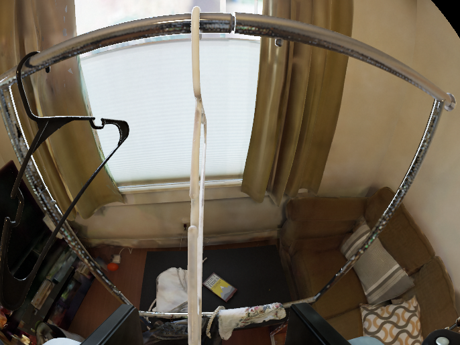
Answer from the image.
Prompt: Shift the hand to face the dark hanger at (9, 285): how much over and up or down?
Response: Left by 227 mm, then down by 47 mm

Prompt: Shift the hand to face the clothes rack at (283, 31): how much over and up or down?
Response: Right by 66 mm, then up by 208 mm

Prompt: Shift the hand to face pixel (188, 259): how much over and up or down?
Response: Left by 17 mm, then up by 10 mm

Prompt: Shift the hand to face pixel (176, 19): how much over and up or down?
Response: Left by 33 mm, then up by 210 mm

Prompt: Shift the hand to face pixel (115, 122): how much over and up or down?
Response: Left by 198 mm, then up by 212 mm

Prompt: Left or right: where is the white hanger at (195, 313) relative to the jaws?
Response: Left

